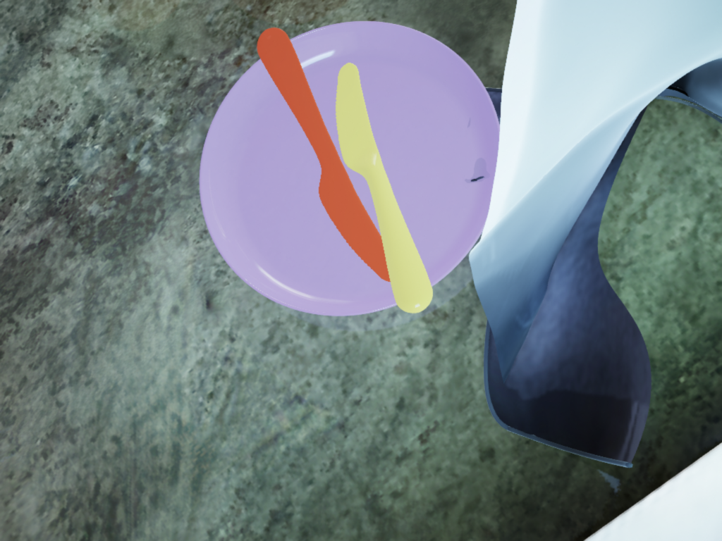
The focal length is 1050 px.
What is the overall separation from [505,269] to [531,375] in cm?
7.7

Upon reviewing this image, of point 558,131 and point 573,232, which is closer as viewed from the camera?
point 558,131

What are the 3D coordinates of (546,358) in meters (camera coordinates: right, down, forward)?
(0.102, 0.048, 0.581)

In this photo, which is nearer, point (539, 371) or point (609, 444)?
point (609, 444)

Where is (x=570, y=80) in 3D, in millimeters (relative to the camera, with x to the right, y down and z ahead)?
(47, -43, 237)

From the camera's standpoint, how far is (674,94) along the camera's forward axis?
608mm

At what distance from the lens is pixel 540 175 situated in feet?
1.24

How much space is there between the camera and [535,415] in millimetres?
579

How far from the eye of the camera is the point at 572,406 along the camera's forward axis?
55.9cm

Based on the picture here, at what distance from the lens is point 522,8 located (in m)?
0.12

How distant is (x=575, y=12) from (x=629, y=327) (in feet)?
1.13

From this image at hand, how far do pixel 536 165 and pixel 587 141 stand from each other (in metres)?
0.17

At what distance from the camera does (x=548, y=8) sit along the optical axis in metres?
0.15

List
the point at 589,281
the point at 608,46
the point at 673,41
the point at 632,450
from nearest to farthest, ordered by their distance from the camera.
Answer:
the point at 608,46 → the point at 673,41 → the point at 632,450 → the point at 589,281

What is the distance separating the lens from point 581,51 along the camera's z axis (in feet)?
0.73

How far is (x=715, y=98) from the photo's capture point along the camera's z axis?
0.56m

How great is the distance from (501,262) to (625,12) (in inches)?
11.50
